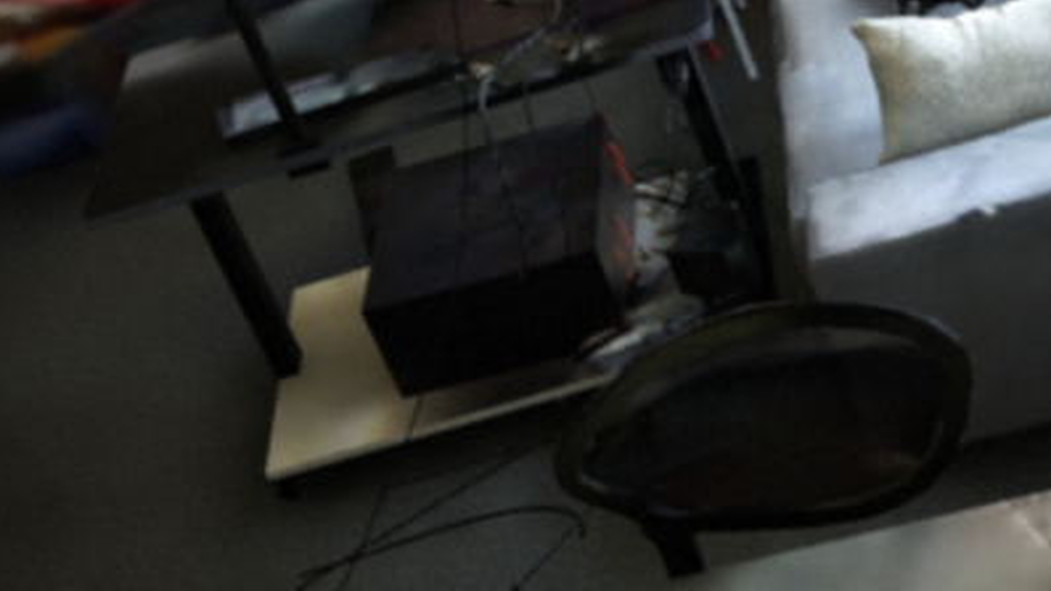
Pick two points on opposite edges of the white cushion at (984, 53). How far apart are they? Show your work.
True size: about 21.4 cm
Opposite edges: (976, 10), (999, 132)
Apparent size = sqrt((999 - 976)^2 + (132 - 10)^2) = 124 px
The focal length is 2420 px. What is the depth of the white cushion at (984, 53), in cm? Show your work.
Depth = focal length * true size / apparent size = 2420 * 21.4 / 124 = 417.6 cm
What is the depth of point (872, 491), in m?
3.156
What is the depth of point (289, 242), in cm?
559.9
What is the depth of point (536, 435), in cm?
465.3
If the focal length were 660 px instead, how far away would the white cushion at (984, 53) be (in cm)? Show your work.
Depth = focal length * true size / apparent size = 660 * 21.4 / 124 = 113.9 cm
